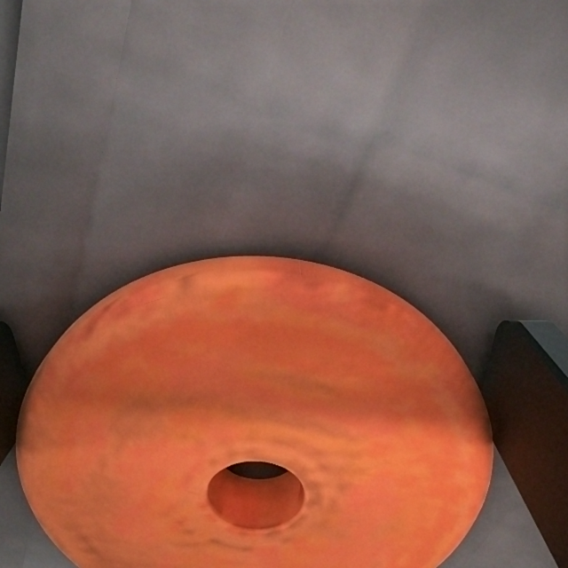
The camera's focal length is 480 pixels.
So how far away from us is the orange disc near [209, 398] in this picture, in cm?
7.6
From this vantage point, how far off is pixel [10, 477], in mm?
99
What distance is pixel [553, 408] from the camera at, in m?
0.065
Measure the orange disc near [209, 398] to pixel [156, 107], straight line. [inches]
1.8
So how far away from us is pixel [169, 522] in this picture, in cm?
8.9
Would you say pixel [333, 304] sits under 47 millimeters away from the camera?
no
